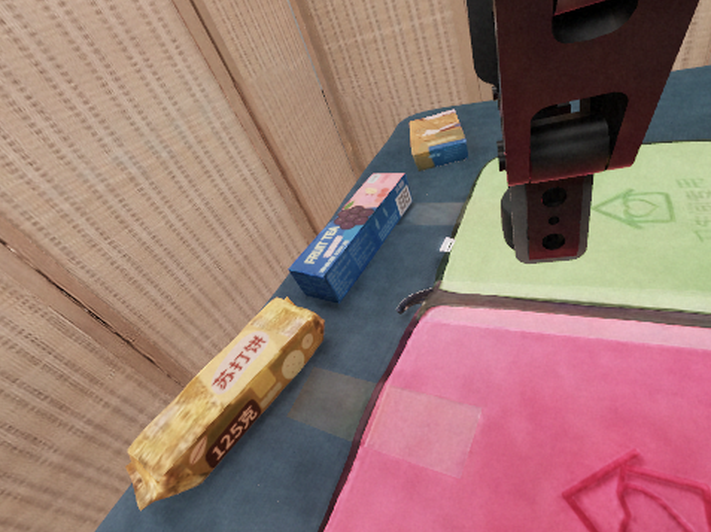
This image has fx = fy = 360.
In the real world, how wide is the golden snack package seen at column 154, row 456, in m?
Approximately 0.066 m.
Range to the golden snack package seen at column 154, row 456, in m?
The camera is 0.273 m from the golden snack package seen at column 154, row 456.
